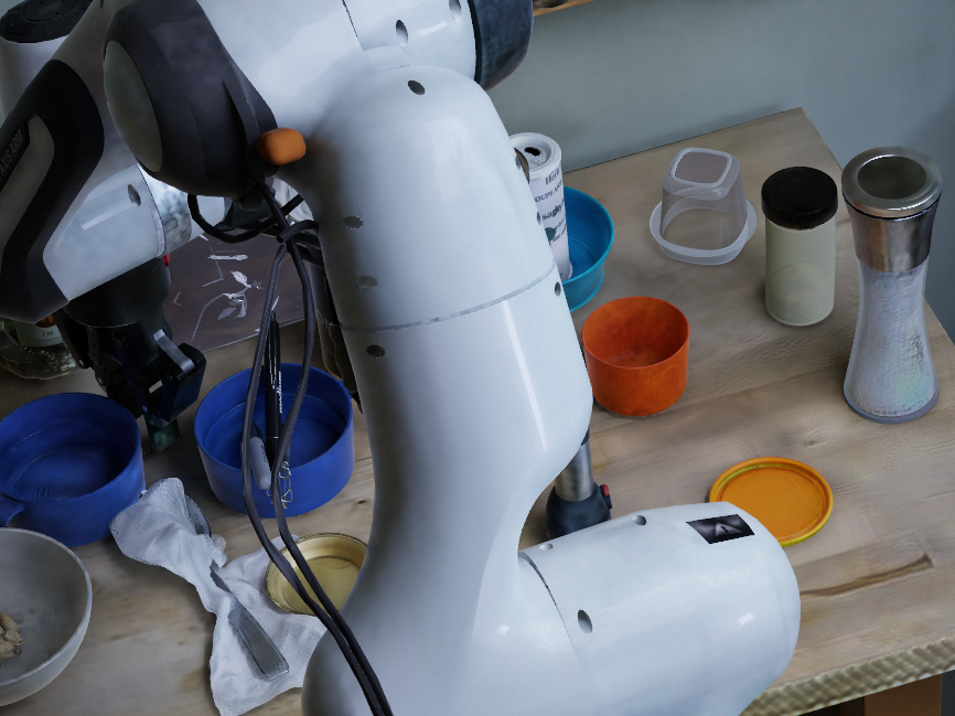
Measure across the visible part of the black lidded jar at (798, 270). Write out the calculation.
Real size ≈ 4.7 cm
Opposite edges: (765, 270), (834, 270)
Apparent size = 834 - 765 = 69 px
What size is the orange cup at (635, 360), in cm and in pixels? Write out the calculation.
Real size ≈ 8.4 cm
Opposite edges: (635, 297), (635, 415)
Apparent size = 415 - 297 = 118 px
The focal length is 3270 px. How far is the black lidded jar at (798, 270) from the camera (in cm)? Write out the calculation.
Depth = focal length · real size / apparent size = 3270 · 4.7 / 69 = 222.7 cm
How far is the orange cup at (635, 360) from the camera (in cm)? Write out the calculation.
Depth = focal length · real size / apparent size = 3270 · 8.4 / 118 = 232.8 cm
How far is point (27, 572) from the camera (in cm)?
212.7
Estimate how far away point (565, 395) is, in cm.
154.2
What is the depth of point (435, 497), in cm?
154.2
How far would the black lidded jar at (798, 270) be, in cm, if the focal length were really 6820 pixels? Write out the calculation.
Depth = focal length · real size / apparent size = 6820 · 4.7 / 69 = 464.6 cm
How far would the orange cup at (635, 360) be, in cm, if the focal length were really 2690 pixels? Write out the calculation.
Depth = focal length · real size / apparent size = 2690 · 8.4 / 118 = 191.5 cm
